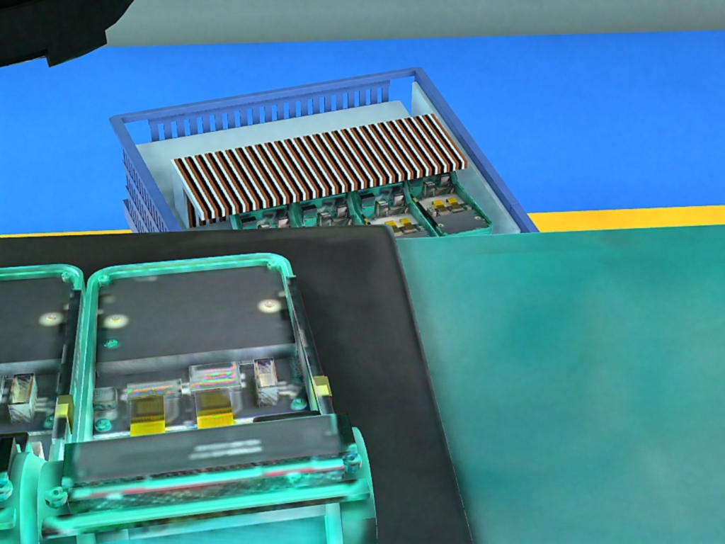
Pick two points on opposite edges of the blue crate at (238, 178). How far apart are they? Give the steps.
Real span ≈ 49.6 cm
Edge pixels: (121, 149), (481, 150)
Span in pixels = √((481 - 121)² + (150 - 149)²) = 360 px
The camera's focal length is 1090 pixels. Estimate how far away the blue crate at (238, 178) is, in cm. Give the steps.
Depth = focal length · real span / span in pixels = 1090 · 49.6 / 360 = 150.2 cm
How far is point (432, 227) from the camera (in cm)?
137.9
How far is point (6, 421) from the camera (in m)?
0.340
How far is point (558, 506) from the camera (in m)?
0.335
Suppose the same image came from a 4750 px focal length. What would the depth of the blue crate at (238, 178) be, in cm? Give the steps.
Depth = focal length · real span / span in pixels = 4750 · 49.6 / 360 = 654.4 cm
